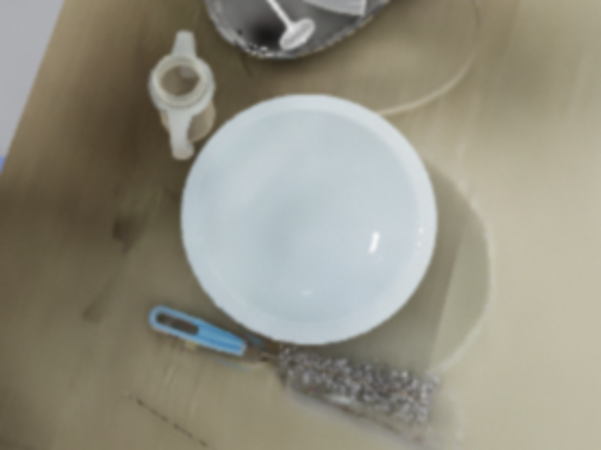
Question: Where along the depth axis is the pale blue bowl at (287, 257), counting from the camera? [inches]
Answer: 28.4

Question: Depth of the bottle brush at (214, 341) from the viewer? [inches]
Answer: 27.5

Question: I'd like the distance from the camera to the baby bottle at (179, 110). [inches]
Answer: 26.2

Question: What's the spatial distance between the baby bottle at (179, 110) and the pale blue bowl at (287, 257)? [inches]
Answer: 6.1

